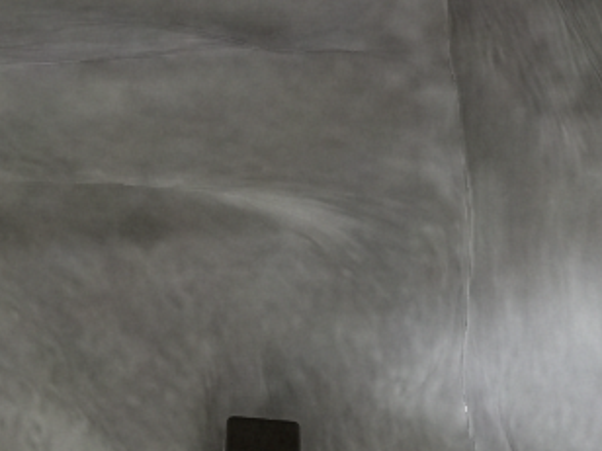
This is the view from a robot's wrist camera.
- Camera-to-surface at 442,49 range? Reply in plain English.
- The depth of the surface at 442,49 is 153 millimeters.
- Along the viewing direction, how far away is the surface at 81,381? Reply in plain English.
- The camera depth at the surface at 81,381 is 169 millimeters.
- Is the gap between the camera and the surface at 264,327 smaller than 220 millimeters?
- Yes.
- If you stretched a string from the surface at 372,346 straight to the surface at 264,327, how long would it be? Reply in plain English.
- Taking depth into account, the surface at 372,346 and the surface at 264,327 are 11 millimeters apart.
- how far is the surface at 341,20 from the surface at 81,381 in real life
Reply in plain English.
- The surface at 81,381 and the surface at 341,20 sit about 47 millimeters from each other.
- Determine the distance from the surface at 442,49 to the surface at 223,266. Reply in plain English.
- The estimated distance from the surface at 223,266 to the surface at 442,49 is 31 millimeters.
- Camera distance of the surface at 341,20? Reply in plain English.
- The depth of the surface at 341,20 is 154 millimeters.
